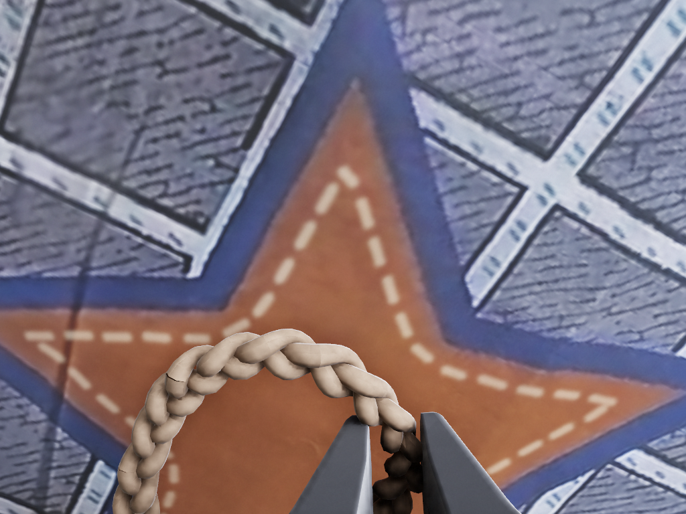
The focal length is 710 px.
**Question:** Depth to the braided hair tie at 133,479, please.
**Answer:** 11.1 cm

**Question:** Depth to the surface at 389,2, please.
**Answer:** 10.4 cm

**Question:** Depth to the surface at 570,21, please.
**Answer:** 10.5 cm

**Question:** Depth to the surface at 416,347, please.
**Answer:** 13.4 cm

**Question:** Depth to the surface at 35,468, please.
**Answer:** 15.0 cm

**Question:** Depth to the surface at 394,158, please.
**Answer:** 11.7 cm

